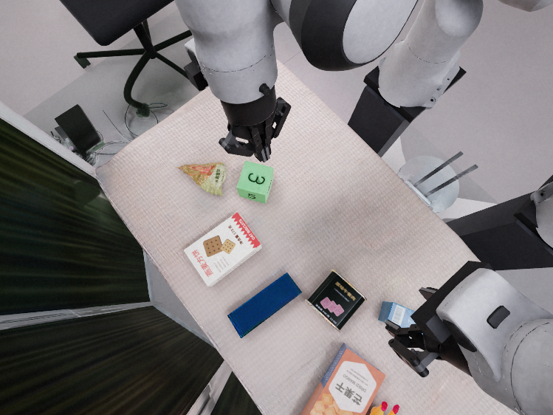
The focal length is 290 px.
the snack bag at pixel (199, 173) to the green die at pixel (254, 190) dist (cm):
14.9
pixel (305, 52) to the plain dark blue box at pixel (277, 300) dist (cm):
49.9
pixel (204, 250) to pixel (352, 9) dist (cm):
53.1
